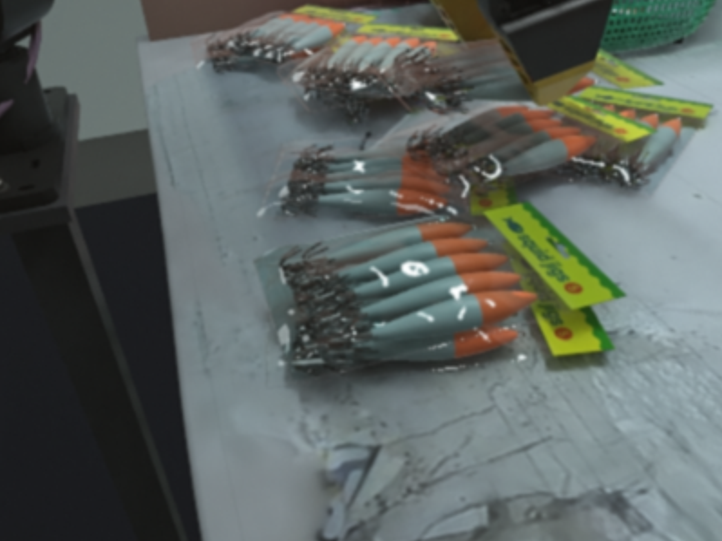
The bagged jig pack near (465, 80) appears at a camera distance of 41.1 cm.
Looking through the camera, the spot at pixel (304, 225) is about 45.1 cm away.
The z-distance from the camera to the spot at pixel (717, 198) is 44.7 cm.
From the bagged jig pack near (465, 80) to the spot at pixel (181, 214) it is 20.3 cm.
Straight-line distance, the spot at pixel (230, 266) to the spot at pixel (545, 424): 20.5 cm.
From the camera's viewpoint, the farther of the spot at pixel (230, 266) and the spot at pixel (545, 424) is the spot at pixel (230, 266).
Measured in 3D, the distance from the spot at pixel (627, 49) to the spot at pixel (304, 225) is 38.9 cm.
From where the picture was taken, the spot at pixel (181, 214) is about 47.2 cm away.
